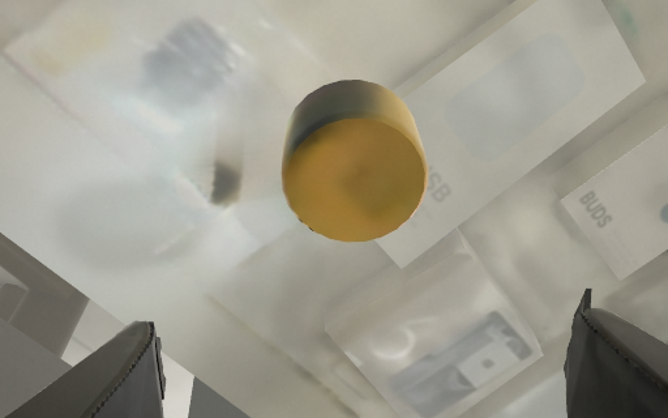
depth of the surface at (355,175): 0.140 m
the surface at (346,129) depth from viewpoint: 0.135 m
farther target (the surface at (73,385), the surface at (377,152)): the surface at (377,152)
